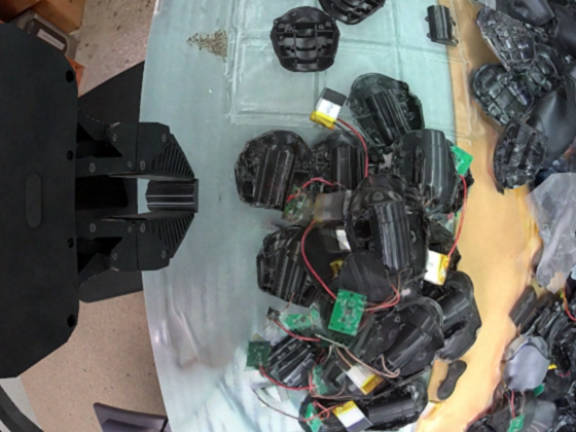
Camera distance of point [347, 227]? 17.1 centimetres
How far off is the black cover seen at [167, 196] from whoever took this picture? 19.5 centimetres
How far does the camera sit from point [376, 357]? 17.3 centimetres
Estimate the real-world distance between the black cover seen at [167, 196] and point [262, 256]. 8.2 centimetres
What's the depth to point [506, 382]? 21.5 centimetres
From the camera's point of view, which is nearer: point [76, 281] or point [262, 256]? Point [76, 281]
